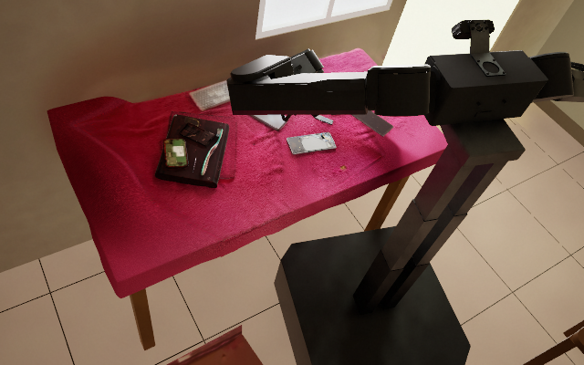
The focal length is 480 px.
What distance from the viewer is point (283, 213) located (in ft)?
4.64

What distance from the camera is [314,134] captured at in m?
1.62

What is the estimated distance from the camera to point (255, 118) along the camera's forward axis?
1.63 m

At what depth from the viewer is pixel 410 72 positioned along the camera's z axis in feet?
3.33

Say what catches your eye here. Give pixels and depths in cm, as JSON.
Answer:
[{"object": "dark rectangular slab", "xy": [214, 161], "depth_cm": 146.2}, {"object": "green circuit board", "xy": [173, 157], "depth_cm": 143.0}, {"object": "phone", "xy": [299, 144], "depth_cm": 158.5}, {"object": "pink cloth", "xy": [140, 240], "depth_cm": 129.0}, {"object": "bubble wrapped package", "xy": [210, 93], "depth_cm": 165.6}]

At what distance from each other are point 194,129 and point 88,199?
15.42 inches

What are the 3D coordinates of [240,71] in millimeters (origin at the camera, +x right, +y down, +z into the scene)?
(-122, -263, 1151)

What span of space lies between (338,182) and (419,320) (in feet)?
2.25

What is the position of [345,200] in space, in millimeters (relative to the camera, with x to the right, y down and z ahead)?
(172, 57, 1562)

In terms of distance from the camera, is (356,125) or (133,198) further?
(356,125)

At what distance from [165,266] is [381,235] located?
1.04 metres

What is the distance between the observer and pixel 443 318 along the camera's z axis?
1843 mm

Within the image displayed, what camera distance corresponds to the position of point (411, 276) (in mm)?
1609

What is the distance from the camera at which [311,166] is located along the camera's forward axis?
5.068 ft

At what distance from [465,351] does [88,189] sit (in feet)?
4.62

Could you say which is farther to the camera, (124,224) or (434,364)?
(434,364)

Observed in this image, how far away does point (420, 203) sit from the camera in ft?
4.31

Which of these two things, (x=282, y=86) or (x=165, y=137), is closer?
(x=282, y=86)
